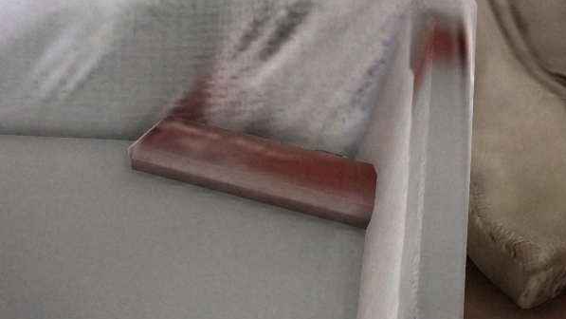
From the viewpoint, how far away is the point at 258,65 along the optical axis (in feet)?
1.957

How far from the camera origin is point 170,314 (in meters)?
0.566

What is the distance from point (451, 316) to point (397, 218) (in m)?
0.047

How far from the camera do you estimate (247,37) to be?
0.594 m

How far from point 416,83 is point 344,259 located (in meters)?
0.039

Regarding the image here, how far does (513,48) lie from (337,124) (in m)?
0.044

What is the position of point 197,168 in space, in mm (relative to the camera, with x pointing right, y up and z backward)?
(-18, -2, -593)

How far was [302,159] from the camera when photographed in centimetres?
59.3

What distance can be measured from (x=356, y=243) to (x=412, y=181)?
0.131 feet

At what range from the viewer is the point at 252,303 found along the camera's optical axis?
568mm

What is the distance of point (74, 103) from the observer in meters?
0.605

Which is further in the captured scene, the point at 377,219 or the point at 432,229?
the point at 377,219

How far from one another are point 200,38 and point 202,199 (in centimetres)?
3.4

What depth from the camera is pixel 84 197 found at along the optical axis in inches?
23.33

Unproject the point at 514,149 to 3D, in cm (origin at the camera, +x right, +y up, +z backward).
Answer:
(4.8, 0.2, -59.1)

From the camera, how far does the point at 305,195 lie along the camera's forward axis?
0.585 m

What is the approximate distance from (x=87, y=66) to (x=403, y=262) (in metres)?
0.102

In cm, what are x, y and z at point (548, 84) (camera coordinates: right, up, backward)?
(5.6, 1.6, -60.5)

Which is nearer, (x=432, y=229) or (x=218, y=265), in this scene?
(x=432, y=229)

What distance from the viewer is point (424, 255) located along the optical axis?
0.518 m
